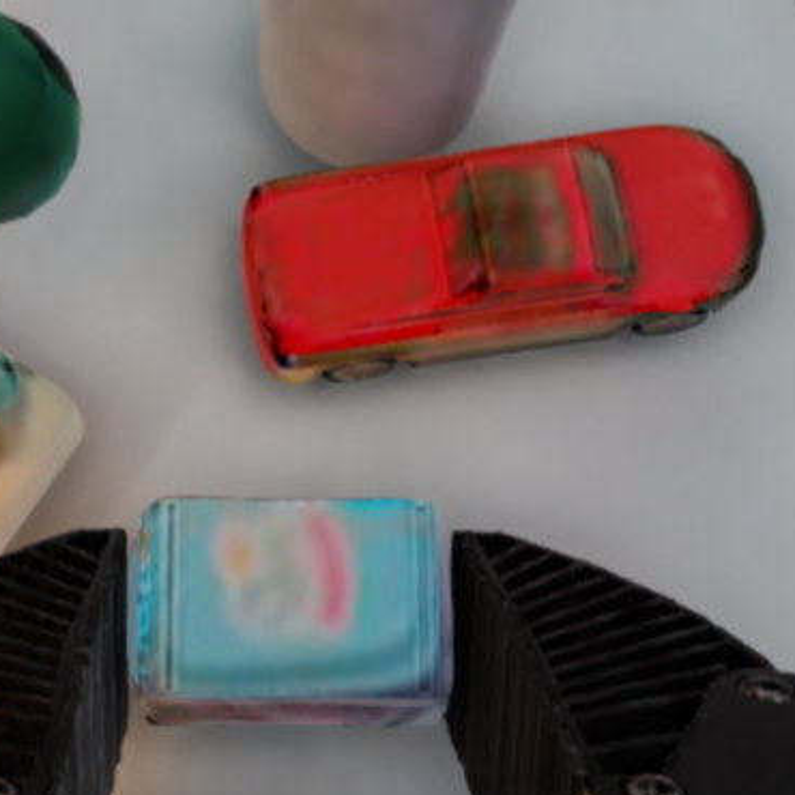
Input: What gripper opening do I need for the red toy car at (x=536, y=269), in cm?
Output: about 3.0 cm
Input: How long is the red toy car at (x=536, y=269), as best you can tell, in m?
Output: about 0.073 m
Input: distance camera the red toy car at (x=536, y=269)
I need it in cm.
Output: about 19.1 cm
